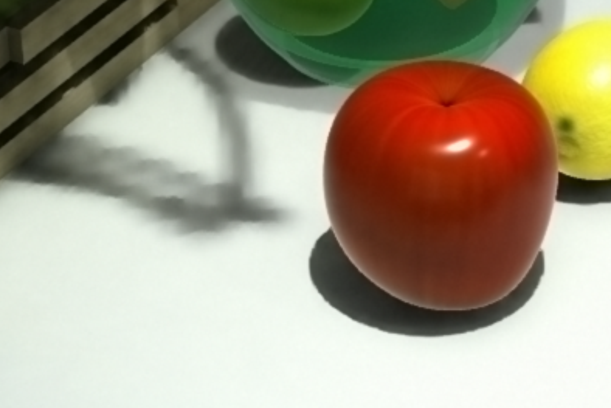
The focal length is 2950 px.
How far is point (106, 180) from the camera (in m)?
1.030
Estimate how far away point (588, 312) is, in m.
0.957
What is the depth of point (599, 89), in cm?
98.7
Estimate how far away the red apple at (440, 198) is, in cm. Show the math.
Actual size ~ 8.1 cm
Edge pixels: (440, 60), (440, 310)
Size in the image = 310 - 60 = 250 px
Depth = focal length * actual size / size in the image = 2950 * 8.1 / 250 = 95.6 cm
